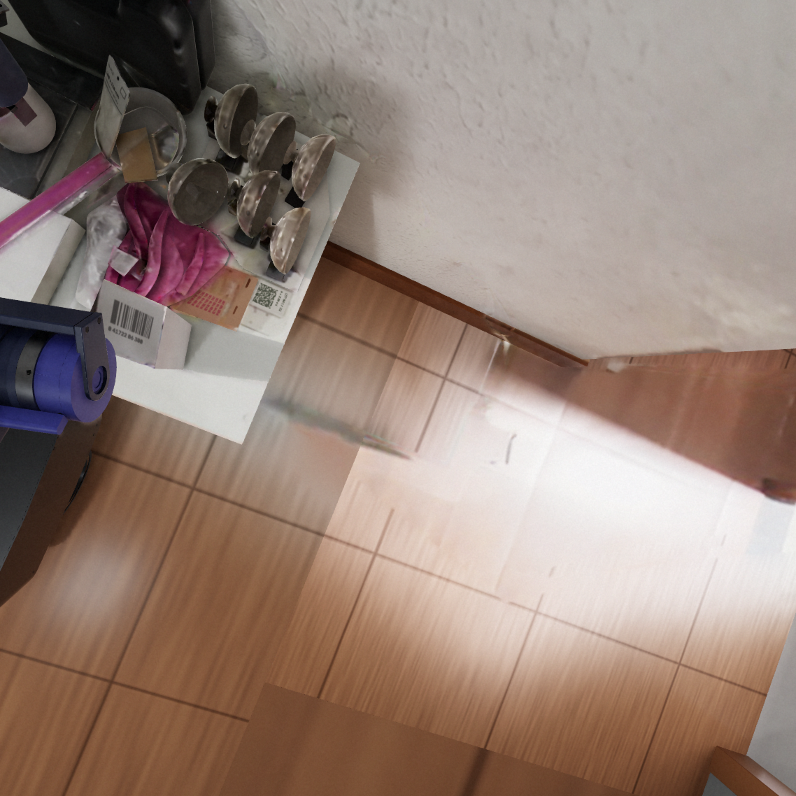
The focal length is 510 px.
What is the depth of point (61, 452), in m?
1.06
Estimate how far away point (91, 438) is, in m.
1.25
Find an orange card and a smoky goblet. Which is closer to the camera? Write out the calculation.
Orange card: pixel (228, 297), depth ~ 78.9 cm
Smoky goblet: pixel (233, 105), depth ~ 68.0 cm
Compare the depths: 68.0 < 78.9
Closer to the camera: smoky goblet
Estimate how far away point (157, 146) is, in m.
0.72
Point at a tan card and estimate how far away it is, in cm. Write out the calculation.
Position in the image: (136, 143)
Edges: (130, 131), (141, 181)
Span in the image = sqrt((141 - 130)**2 + (181 - 131)**2) = 51 px
True span ~ 7.0 cm
Depth = focal length * true span / span in the image = 510 * 7.0 / 51 = 70.0 cm
